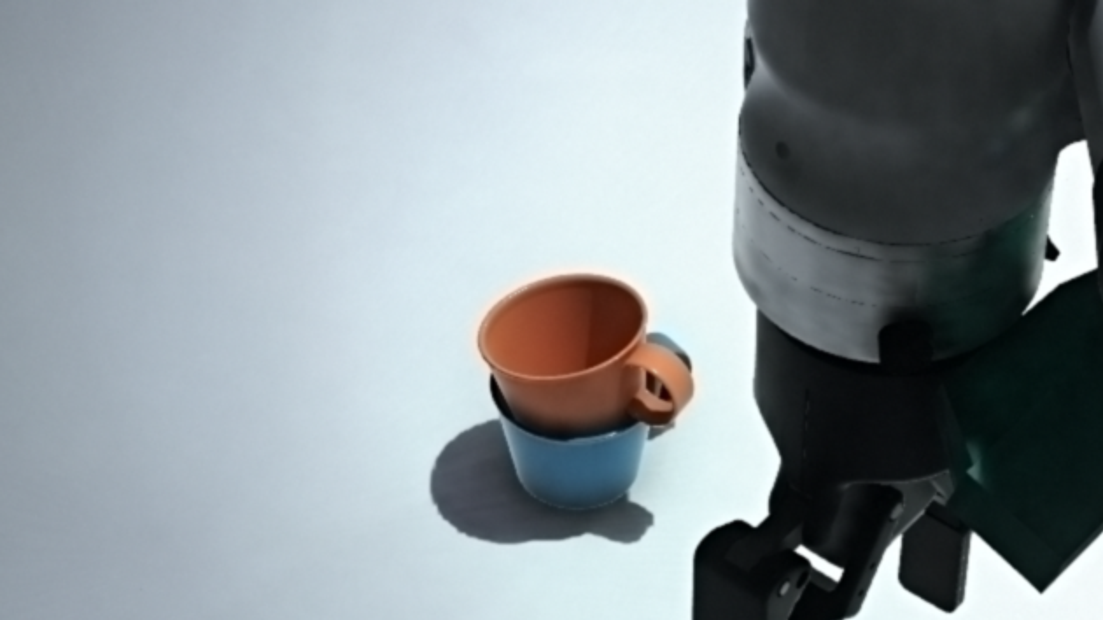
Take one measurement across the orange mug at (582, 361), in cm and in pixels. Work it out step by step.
Real size ~ 5.5 cm
Edge pixels: (506, 402), (645, 328)
Size in the image = sqrt((645 - 506)**2 + (402 - 328)**2) = 157 px
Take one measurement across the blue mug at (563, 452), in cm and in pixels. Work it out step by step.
Real size ~ 5.0 cm
Edge pixels: (504, 433), (637, 476)
Size in the image = sqrt((637 - 504)**2 + (476 - 433)**2) = 140 px
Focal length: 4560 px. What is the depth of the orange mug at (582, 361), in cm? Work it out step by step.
Distance = focal length * real size / size in the image = 4560 * 5.5 / 157 = 159.7 cm
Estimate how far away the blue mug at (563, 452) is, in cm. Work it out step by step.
Distance = focal length * real size / size in the image = 4560 * 5.0 / 140 = 162.9 cm
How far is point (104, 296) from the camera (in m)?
1.646
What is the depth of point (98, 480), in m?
1.587
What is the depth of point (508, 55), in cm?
173.9
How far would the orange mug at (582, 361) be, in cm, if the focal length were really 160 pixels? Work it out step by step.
Distance = focal length * real size / size in the image = 160 * 5.5 / 157 = 5.6 cm
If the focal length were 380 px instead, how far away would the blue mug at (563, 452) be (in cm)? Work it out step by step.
Distance = focal length * real size / size in the image = 380 * 5.0 / 140 = 13.6 cm
